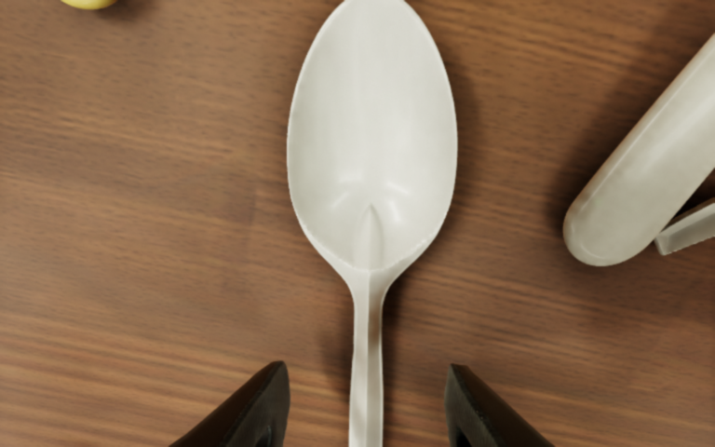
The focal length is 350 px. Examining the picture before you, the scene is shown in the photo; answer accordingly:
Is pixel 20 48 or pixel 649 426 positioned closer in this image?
pixel 20 48

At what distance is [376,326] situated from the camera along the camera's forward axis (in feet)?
0.31

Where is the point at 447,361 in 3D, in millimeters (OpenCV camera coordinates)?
(28, 43, 109)

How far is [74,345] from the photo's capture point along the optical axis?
11.4 cm

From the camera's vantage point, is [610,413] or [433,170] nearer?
[433,170]

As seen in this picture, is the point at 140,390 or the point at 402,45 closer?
the point at 402,45

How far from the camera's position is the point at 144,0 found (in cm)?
7.8

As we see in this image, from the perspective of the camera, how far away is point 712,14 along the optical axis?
0.241 feet

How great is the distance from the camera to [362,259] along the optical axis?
0.280ft

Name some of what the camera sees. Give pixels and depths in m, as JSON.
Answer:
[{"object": "white spoon", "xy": [365, 144], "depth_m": 0.083}]

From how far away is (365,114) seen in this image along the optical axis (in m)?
0.08

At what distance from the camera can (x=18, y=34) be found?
0.267 feet

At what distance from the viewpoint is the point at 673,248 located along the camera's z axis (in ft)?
0.29

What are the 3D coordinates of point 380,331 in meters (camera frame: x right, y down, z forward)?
(0.006, 0.030, 0.097)

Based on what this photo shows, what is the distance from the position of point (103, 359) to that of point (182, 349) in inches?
1.09

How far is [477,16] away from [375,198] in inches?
1.80

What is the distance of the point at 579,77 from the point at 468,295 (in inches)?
2.35

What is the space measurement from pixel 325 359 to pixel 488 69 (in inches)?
3.63
